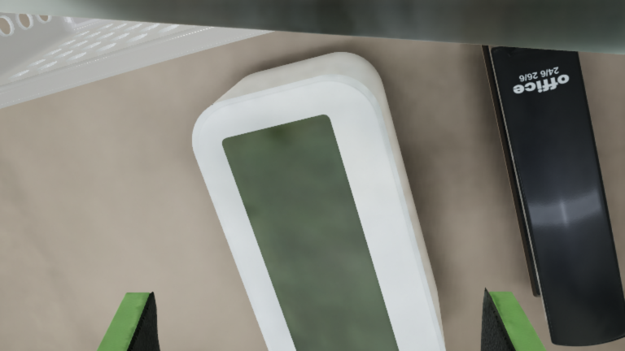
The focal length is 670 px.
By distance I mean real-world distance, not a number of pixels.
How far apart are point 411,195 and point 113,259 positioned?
0.503ft

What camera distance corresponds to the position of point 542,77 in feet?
0.749

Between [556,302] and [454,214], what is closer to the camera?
[556,302]

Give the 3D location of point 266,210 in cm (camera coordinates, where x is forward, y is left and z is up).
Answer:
(25.4, 1.7, -1.3)

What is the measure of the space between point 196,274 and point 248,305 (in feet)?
0.098

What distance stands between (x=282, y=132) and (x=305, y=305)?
0.241 ft

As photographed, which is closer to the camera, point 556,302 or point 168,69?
point 556,302

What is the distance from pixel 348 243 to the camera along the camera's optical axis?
25.4 cm

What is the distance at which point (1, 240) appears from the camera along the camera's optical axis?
0.341 m

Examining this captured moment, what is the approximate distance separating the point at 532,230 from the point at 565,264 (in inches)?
0.65

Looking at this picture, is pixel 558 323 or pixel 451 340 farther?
pixel 451 340

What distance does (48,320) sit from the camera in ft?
1.172

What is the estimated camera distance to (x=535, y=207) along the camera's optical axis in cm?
23.5

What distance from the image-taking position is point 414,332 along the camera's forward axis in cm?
26.6

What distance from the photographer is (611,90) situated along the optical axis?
0.855ft

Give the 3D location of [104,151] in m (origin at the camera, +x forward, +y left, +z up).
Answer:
(0.310, 0.097, 0.011)

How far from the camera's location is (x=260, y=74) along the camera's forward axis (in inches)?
10.76
